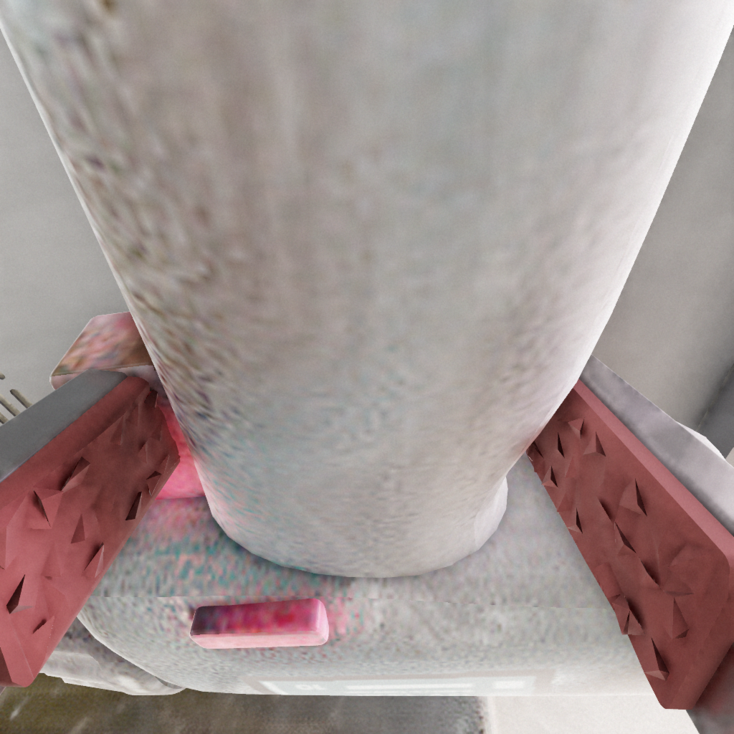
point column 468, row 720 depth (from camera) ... 22 cm
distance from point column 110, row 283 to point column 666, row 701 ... 13 cm
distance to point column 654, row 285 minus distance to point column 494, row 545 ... 4 cm
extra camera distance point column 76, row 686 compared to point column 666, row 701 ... 23 cm
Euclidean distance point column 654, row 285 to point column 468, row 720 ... 22 cm
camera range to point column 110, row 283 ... 12 cm
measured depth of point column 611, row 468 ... 5 cm
